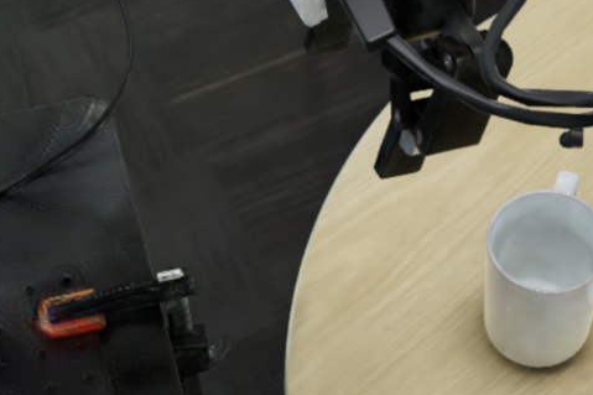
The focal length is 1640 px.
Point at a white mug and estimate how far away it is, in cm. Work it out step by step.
Pixel: (545, 244)
Edges: (546, 366), (549, 189)
Span in pixels = √((549 - 546)² + (366 - 189)²) = 177 px
True span ≈ 13.7 cm
Distance from the camera = focal length × true span / span in pixels = 1640 × 13.7 / 177 = 126.9 cm
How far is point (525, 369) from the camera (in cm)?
125.5
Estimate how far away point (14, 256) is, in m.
1.122
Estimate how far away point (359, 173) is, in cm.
136.3
